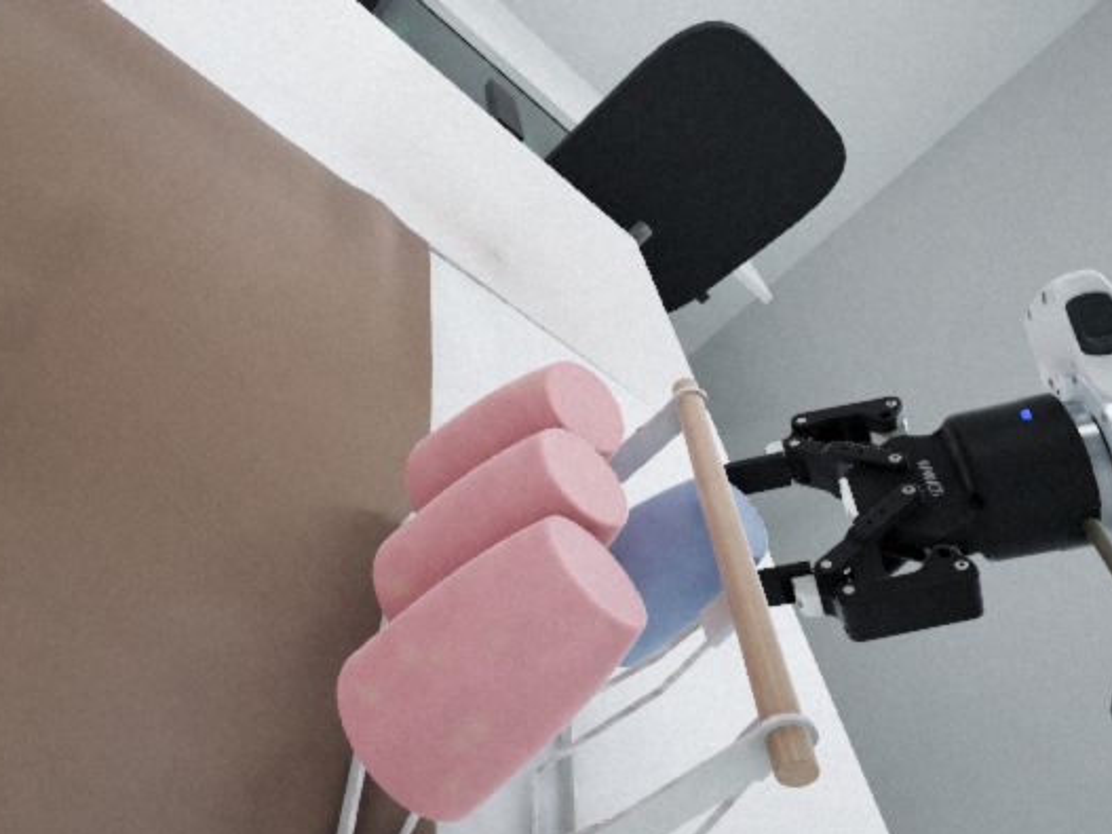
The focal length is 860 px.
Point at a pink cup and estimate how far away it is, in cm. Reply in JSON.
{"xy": [484, 678], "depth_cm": 29.7}
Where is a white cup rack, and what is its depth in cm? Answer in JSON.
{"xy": [756, 752], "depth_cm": 29.8}
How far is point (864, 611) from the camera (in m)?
0.384
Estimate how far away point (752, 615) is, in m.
0.333
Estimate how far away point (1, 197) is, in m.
0.474
